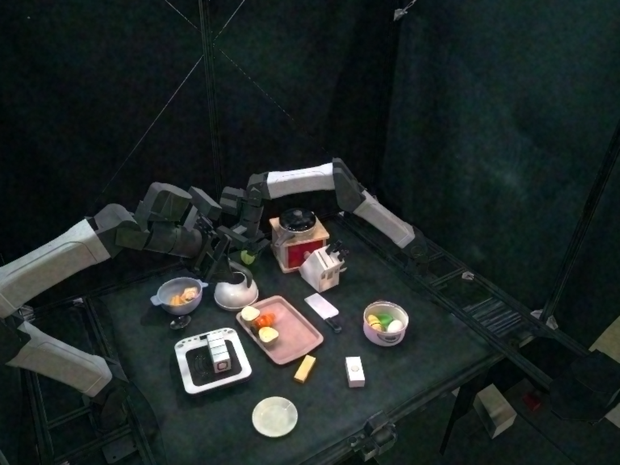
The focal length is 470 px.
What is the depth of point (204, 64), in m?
1.193
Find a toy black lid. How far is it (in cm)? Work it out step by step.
Pixel: (292, 216)
Edges: (278, 219), (316, 219)
Size in pixels = 316 − 278 = 38 px
Real size ≈ 11.3 cm
Depth = focal length × real size / size in pixels = 470 × 11.3 / 38 = 139.8 cm
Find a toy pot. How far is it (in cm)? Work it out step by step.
Pixel: (381, 305)
Edges: (363, 316), (405, 330)
Size in pixels = √((405 − 363)² + (330 − 316)²) = 44 px
Real size ≈ 11.2 cm
Depth = focal length × real size / size in pixels = 470 × 11.2 / 44 = 119.6 cm
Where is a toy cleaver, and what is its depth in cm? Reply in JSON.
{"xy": [321, 306], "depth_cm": 131.2}
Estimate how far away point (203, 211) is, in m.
0.854
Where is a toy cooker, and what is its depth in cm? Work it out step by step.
Pixel: (196, 347)
Edges: (179, 371), (243, 350)
Size in pixels = √((243 − 179)² + (371 − 350)²) = 67 px
Real size ≈ 15.3 cm
Depth = focal length × real size / size in pixels = 470 × 15.3 / 67 = 107.3 cm
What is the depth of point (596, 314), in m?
1.196
